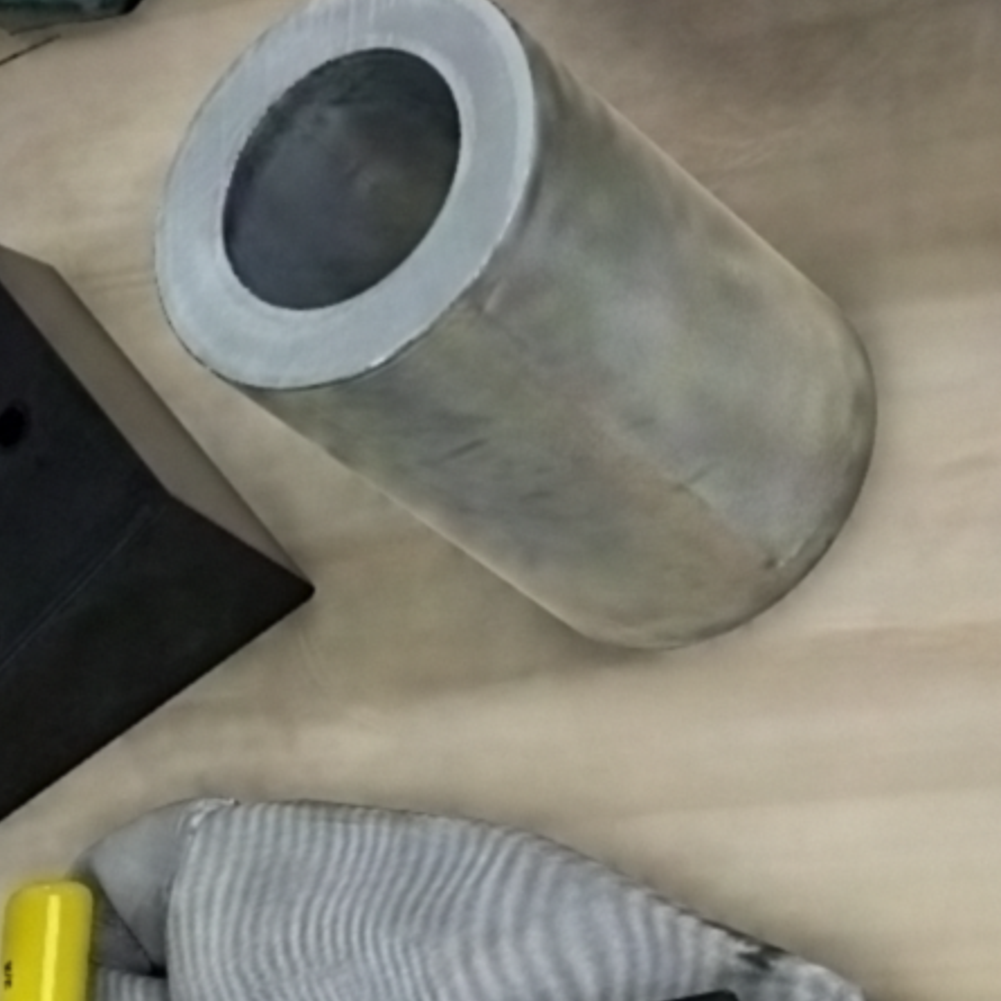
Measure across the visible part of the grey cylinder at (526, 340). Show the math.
Real span ≈ 18.1 cm
Edges: (222, 72), (800, 582)
Span in the image = √((800 − 222)² + (582 − 72)²) = 771 px
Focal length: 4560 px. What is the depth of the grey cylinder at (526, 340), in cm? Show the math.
Depth = focal length × real span ÷ span in the image = 4560 × 18.1 ÷ 771 = 107.1 cm
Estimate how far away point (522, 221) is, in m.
0.96
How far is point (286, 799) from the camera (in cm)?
114.4
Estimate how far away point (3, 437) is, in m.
1.19
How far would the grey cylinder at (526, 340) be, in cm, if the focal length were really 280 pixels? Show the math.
Depth = focal length × real span ÷ span in the image = 280 × 18.1 ÷ 771 = 6.6 cm
